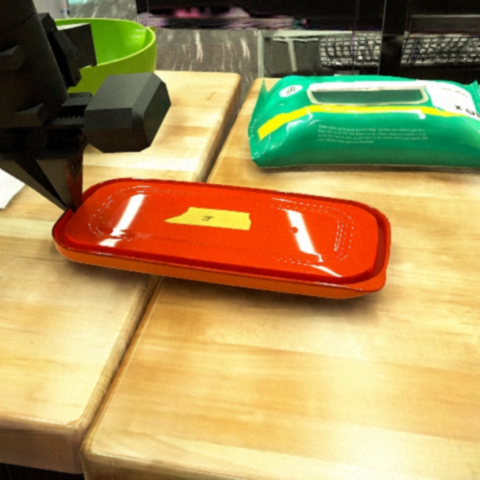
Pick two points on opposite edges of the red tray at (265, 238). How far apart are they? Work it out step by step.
Physical size ~ 24.6 cm
Endpoints: (62, 214), (389, 254)
Apparent size = sqrt((389 - 62)**2 + (254 - 214)**2) = 329 px
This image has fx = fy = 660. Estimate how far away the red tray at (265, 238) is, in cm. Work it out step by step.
Distance = focal length * physical size / apparent size = 660 * 24.6 / 329 = 49.3 cm
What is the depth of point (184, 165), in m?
0.624
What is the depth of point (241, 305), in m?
0.442
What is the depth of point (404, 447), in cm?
33.9
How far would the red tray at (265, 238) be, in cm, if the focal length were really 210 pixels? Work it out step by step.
Distance = focal length * physical size / apparent size = 210 * 24.6 / 329 = 15.7 cm
